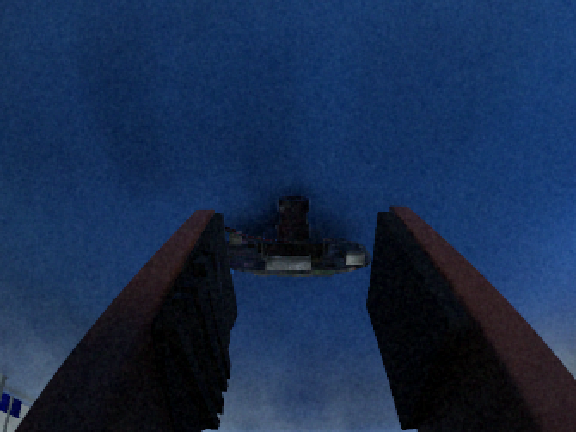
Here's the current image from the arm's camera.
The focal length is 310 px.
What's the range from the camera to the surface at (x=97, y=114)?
about 4.1 inches
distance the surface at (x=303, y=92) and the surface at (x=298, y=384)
about 14.5 inches
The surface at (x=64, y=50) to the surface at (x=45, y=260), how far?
about 6.3 inches
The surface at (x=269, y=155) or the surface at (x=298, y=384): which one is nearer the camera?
the surface at (x=269, y=155)
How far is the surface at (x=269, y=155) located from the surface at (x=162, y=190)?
about 2.1 inches
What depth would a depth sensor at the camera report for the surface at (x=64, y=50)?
about 3.3 inches
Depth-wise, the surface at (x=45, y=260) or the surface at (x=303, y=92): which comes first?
the surface at (x=303, y=92)
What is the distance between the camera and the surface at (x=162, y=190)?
about 5.2 inches
